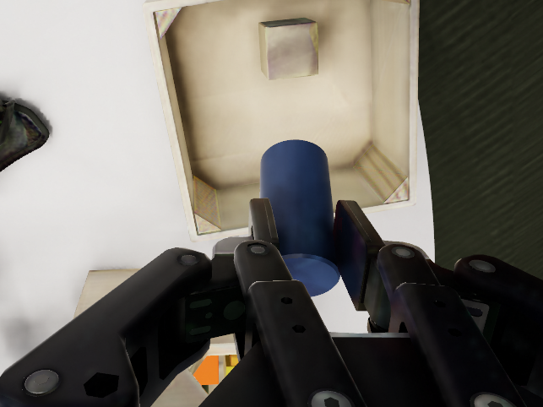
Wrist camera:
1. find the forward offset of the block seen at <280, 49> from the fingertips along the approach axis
0.116 m more.
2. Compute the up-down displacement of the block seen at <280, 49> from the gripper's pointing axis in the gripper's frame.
Offset is 0.051 m up.
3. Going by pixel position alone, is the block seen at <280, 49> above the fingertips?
Yes.
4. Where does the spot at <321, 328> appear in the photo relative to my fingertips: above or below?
The spot at <321, 328> appears below the fingertips in the photo.
